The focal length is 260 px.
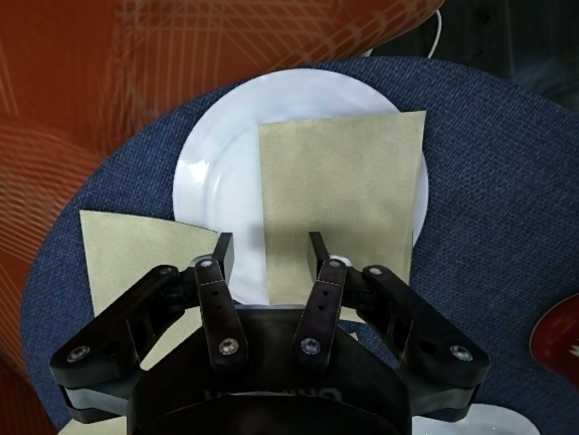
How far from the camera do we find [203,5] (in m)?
0.37

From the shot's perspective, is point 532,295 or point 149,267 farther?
point 532,295

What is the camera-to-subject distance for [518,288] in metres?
0.24

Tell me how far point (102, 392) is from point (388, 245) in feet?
0.57

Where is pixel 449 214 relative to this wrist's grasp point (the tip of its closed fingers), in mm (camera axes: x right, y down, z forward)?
(135, -20, 30)

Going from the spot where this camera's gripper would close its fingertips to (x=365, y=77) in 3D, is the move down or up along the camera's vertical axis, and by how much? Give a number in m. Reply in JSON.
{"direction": "up", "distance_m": 0.109}

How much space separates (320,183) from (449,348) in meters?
0.11

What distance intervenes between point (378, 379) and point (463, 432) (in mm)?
296

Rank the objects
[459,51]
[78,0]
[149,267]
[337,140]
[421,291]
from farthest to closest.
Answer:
[459,51]
[78,0]
[421,291]
[149,267]
[337,140]

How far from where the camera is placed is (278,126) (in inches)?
6.50

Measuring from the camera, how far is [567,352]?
8.96 inches

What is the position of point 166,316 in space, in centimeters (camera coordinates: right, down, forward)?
(-6.2, 4.9, 12.5)

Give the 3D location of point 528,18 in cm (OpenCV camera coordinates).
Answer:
(67.7, -57.0, 80.6)

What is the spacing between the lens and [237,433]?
0.04 m

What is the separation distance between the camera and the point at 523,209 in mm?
213

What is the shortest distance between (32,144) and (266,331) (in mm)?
553

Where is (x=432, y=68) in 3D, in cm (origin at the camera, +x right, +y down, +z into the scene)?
(9.1, -9.6, 17.7)

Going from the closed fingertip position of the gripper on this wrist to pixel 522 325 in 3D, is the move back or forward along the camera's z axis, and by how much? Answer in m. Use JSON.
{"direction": "forward", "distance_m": 0.069}

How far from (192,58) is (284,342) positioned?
447mm

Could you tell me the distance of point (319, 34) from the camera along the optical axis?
1.343 feet

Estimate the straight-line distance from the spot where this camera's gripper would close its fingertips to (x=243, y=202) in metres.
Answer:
0.03

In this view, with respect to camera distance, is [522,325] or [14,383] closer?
[522,325]

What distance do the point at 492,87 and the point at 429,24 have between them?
81.6 cm

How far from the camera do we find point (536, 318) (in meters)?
0.25

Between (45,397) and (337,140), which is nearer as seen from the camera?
(337,140)

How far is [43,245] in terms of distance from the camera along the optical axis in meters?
0.20

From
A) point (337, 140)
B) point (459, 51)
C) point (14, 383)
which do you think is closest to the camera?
point (337, 140)
